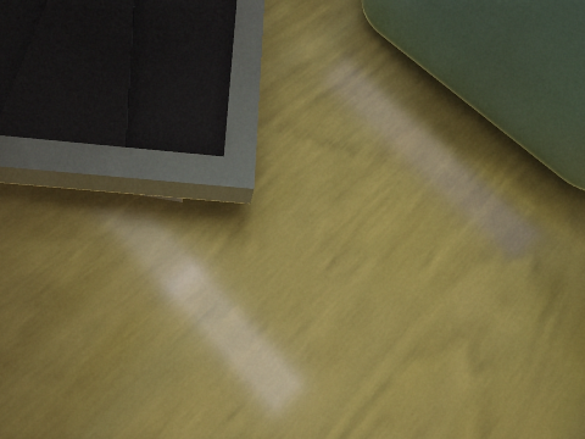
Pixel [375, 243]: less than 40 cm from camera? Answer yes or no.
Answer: Yes
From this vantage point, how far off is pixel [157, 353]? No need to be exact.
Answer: Its depth is about 17 cm.
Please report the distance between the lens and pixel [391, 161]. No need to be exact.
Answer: About 22 cm.
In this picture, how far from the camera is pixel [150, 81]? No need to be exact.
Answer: Maybe 17 cm.
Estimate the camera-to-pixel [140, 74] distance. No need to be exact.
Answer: I'd estimate 17 cm.
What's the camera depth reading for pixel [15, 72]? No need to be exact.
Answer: Somewhere near 16 cm.
